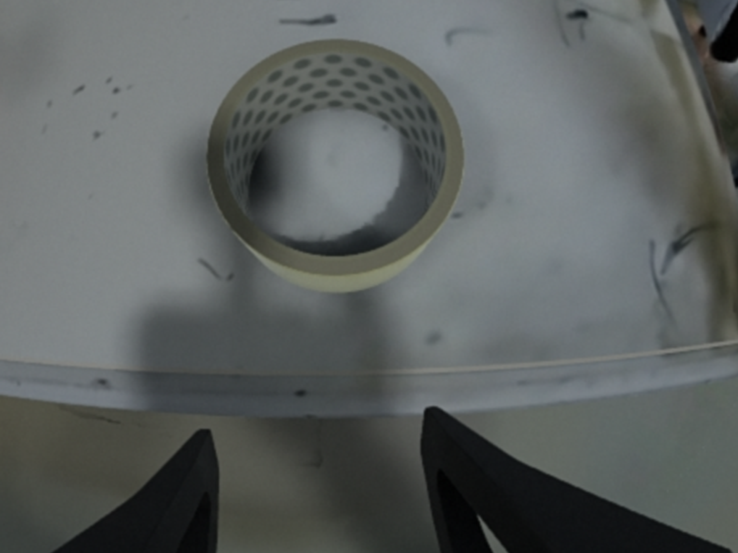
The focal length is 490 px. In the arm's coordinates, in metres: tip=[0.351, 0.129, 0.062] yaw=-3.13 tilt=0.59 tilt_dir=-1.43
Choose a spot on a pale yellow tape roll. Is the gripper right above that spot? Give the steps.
Pale yellow tape roll: pixel (316, 84)
Going straight down, the gripper lands at: (328, 401)
Gap right in the picture ~ 0.005 m (measured in the arm's xy plane; from this camera angle, the point appears left of the landing spot)
Gap up in the picture ~ 0.126 m
Picture right, in the arm's axes = (cos(yaw), sin(yaw)) = (cos(-3.13), sin(-3.13)) = (-1.000, -0.012)
Picture up, in the arm's axes = (-sin(yaw), cos(yaw)) = (0.012, -1.000)
Move = gap right * picture right + gap up * picture up = 0.005 * (-1.000, -0.012) + 0.126 * (0.012, -1.000) = (-0.003, -0.126) m
New position = tip + move = (0.351, 0.129) + (-0.003, -0.126) = (0.348, 0.003) m
Length of the move = sqrt((-0.003)**2 + (-0.126)**2) = 0.126 m
Lined up (within 0.02 m)? 0.126 >= 0.02, so no
